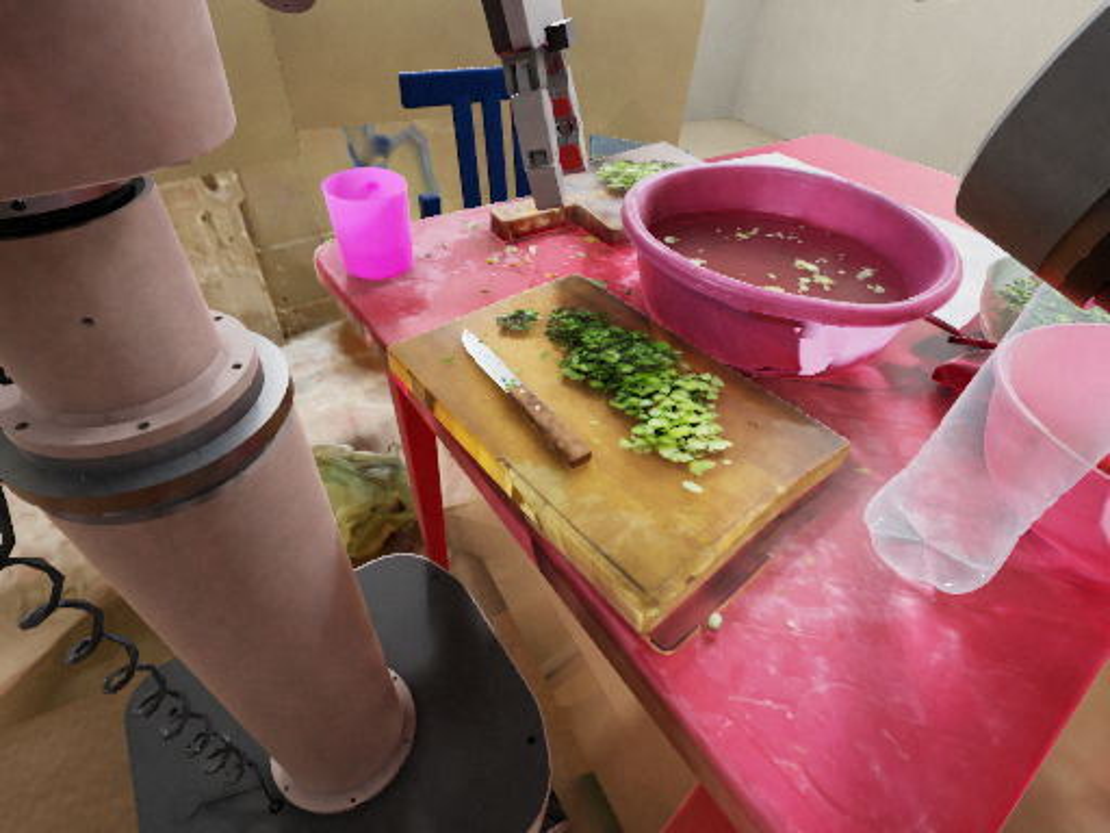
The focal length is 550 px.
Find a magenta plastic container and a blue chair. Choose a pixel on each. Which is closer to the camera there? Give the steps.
Magenta plastic container: pixel (380, 226), depth ≈ 62.9 cm
Blue chair: pixel (445, 90), depth ≈ 124.5 cm
Compare the depths: 62.9 < 124.5
Answer: magenta plastic container
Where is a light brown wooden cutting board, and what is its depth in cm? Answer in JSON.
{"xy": [614, 519], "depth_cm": 39.6}
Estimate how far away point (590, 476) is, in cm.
42.5
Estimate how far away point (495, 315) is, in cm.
57.9
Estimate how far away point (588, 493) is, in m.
0.41
